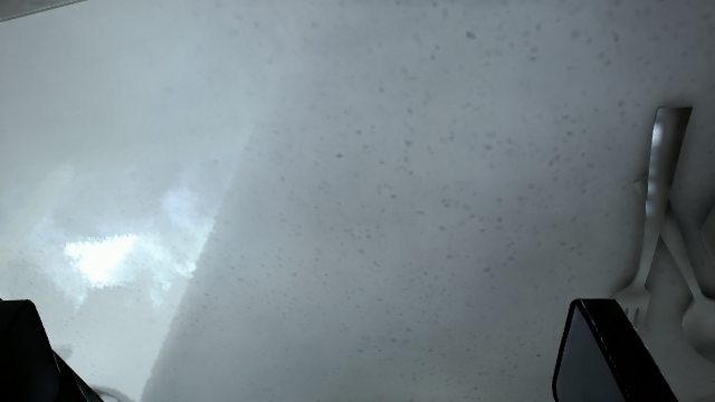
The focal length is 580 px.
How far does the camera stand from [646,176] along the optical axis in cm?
32.0

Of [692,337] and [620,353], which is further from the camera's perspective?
[692,337]

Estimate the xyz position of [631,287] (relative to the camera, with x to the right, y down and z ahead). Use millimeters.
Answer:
(173, 55, 368)

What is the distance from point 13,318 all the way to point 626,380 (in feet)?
0.286

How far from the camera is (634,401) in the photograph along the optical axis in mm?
73

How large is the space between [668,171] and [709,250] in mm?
54

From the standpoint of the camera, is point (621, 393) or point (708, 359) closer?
point (621, 393)

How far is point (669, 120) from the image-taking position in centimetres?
29.4

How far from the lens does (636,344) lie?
0.082 meters

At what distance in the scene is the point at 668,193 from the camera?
0.317m

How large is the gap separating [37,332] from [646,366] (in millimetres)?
92

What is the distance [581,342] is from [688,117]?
250mm

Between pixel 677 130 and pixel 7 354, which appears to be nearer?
pixel 7 354

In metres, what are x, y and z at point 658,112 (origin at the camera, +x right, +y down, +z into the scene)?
(0.151, -0.045, 0.293)

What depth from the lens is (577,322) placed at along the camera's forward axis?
3.61 inches

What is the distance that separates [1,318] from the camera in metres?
0.087

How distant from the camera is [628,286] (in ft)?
1.215
